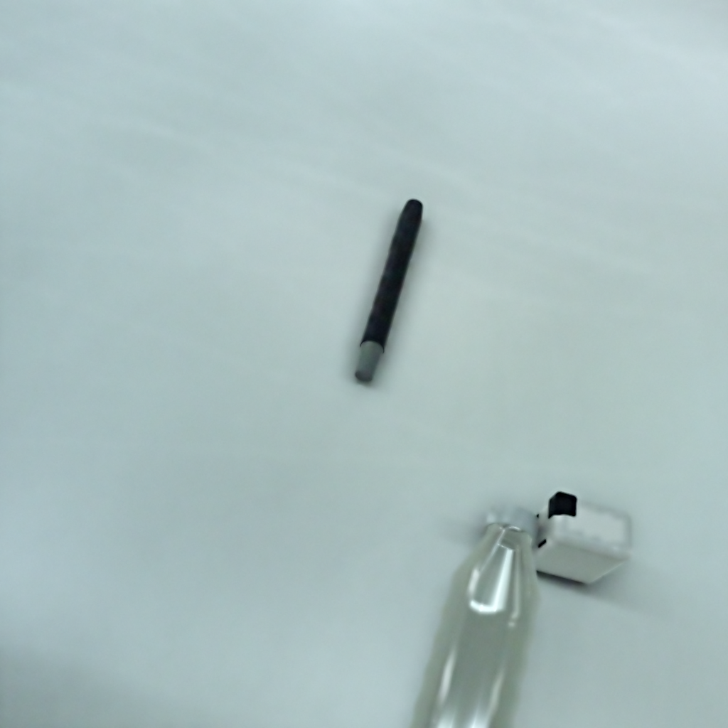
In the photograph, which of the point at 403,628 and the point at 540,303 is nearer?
the point at 403,628

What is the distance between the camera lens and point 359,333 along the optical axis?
38.7 cm

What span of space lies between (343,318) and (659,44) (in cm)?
38.9

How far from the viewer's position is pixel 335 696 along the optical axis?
0.963 feet

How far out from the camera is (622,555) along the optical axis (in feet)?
1.00

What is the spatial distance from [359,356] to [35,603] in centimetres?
17.8

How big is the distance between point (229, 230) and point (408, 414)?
0.467ft

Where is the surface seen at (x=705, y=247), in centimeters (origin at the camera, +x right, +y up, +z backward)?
(21.8, 7.4, -47.3)

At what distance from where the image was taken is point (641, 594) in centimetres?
34.1

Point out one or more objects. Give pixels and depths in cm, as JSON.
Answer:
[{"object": "small white box", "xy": [579, 545], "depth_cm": 30.4}, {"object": "translucent bottle", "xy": [474, 633], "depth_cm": 27.9}, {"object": "black marker pen", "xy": [388, 286], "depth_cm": 38.8}]

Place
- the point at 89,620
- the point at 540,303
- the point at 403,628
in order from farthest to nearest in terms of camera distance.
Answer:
1. the point at 540,303
2. the point at 403,628
3. the point at 89,620

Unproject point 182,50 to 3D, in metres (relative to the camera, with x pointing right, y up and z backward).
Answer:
(-0.116, 0.201, -0.475)

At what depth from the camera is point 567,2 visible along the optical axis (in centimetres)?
59.3

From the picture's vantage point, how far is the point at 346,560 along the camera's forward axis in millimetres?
323

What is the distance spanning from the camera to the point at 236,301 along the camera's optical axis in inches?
15.06

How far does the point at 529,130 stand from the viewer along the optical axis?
0.50 metres

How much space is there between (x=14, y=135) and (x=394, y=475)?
28.2cm

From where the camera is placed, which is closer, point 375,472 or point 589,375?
point 375,472
